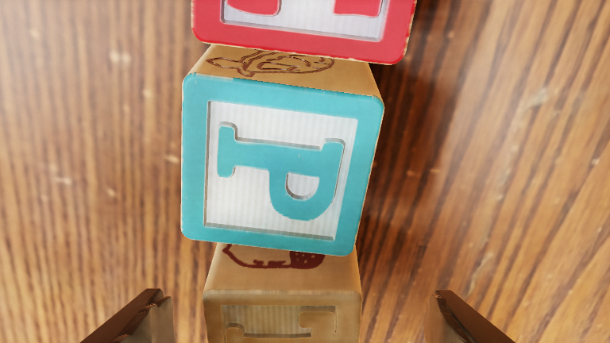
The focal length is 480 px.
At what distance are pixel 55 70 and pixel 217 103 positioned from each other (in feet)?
0.16

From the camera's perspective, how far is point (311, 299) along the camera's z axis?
0.09m

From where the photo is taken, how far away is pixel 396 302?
128 millimetres

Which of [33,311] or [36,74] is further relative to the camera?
[33,311]

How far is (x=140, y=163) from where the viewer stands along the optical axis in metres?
0.11

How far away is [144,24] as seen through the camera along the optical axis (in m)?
0.10

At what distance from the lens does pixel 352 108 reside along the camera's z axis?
0.07 meters

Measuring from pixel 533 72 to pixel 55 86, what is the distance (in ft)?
0.33

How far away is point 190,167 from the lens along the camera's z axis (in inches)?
2.95

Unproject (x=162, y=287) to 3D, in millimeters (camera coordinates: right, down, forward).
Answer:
(-38, 31, 126)

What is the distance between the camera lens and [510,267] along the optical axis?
0.12 meters

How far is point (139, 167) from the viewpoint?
4.31 inches

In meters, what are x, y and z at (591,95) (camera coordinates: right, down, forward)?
(0.060, -0.016, 0.100)

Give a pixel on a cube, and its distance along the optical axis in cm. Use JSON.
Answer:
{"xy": [273, 155], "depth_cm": 7.4}

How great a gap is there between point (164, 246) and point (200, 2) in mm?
74

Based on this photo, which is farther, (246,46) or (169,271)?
(169,271)

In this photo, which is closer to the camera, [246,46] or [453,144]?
[246,46]

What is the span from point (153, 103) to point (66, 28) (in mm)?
22
